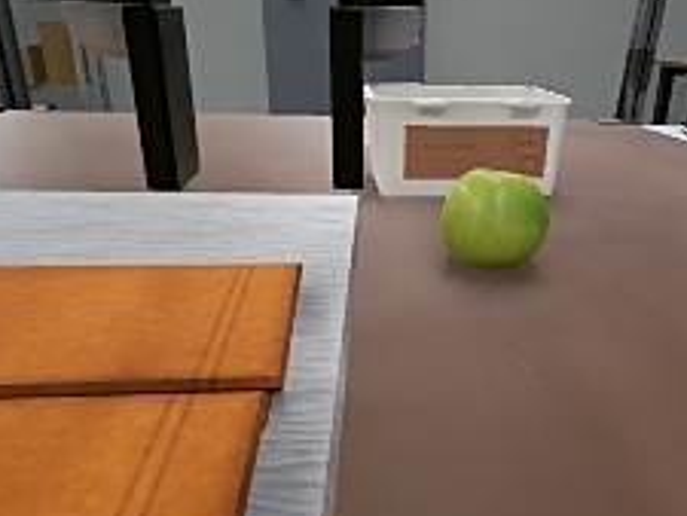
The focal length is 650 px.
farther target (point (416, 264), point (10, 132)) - Point (10, 132)
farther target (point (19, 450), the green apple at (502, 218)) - The green apple at (502, 218)
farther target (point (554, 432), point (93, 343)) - Point (554, 432)
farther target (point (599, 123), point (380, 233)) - Point (599, 123)
